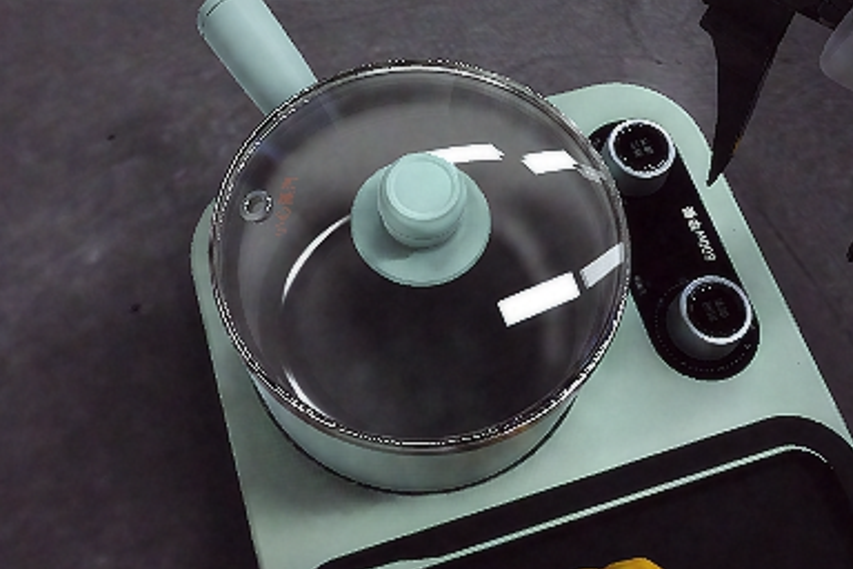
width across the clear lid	15 cm.
